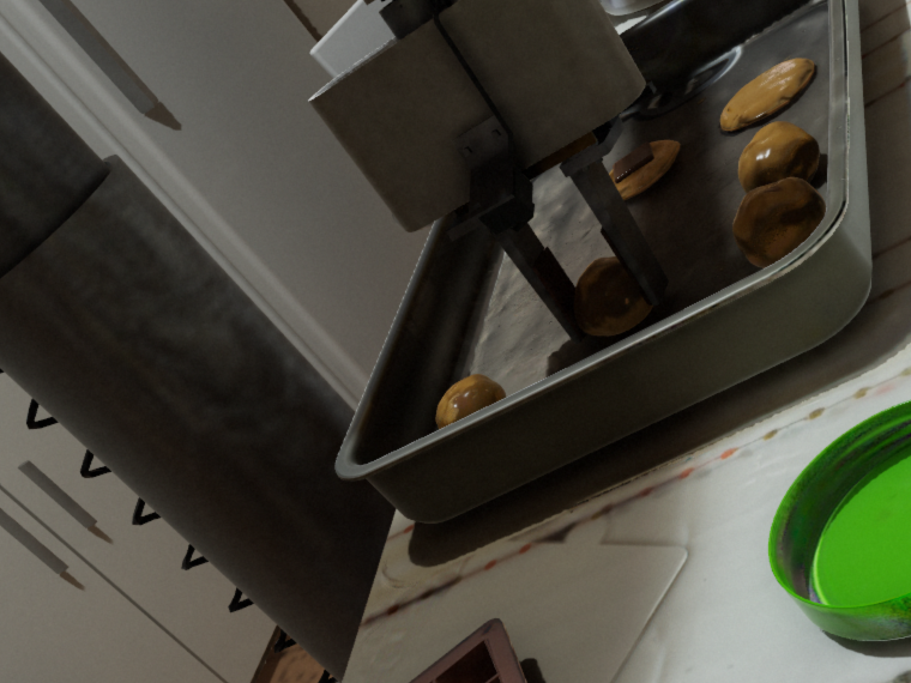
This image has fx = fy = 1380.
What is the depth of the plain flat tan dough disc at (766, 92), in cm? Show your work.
Real size ≈ 6.5 cm
Edge pixels: (720, 124), (813, 62)
Size in the image = sqrt((813 - 720)^2 + (124 - 62)^2) = 112 px
Depth = focal length * real size / size in the image = 1380 * 6.5 / 112 = 80.1 cm
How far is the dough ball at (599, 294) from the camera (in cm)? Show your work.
Real size ≈ 3.8 cm
Edge pixels: (582, 272), (626, 330)
Size in the image = sqrt((626 - 582)^2 + (330 - 272)^2) = 73 px
Depth = focal length * real size / size in the image = 1380 * 3.8 / 73 = 71.8 cm
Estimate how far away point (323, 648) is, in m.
1.050
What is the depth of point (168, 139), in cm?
242.1
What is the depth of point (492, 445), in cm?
66.4
